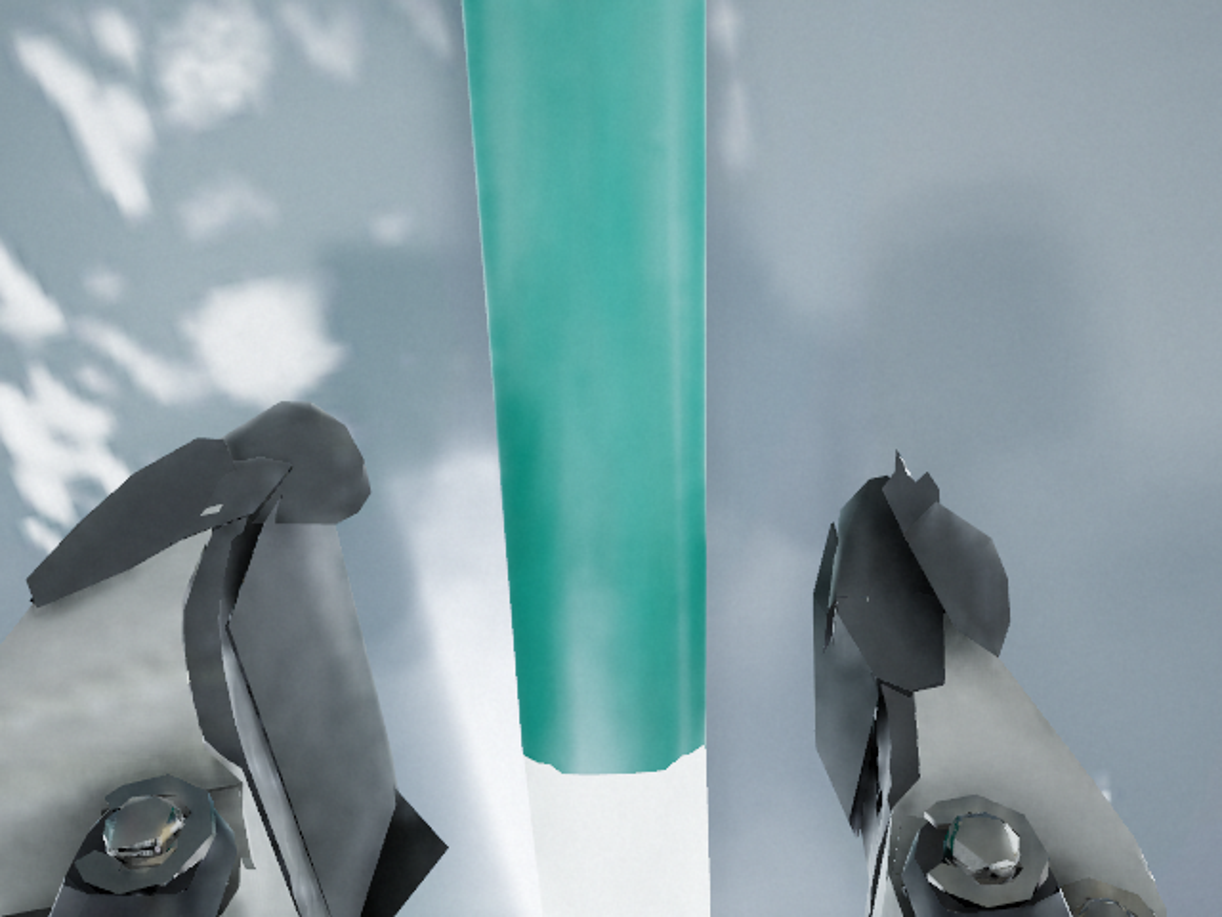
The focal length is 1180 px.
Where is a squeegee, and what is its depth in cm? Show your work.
Pixel: (632, 505)
Endpoints: (498, 458), (706, 457)
Size in the image = sqrt((706 - 498)**2 + (458 - 457)**2) = 208 px
True size ~ 2.0 cm
Depth = focal length * true size / size in the image = 1180 * 2.0 / 208 = 11.3 cm
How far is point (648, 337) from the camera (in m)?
0.11
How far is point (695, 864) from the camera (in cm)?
12.9
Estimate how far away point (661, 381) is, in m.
0.11
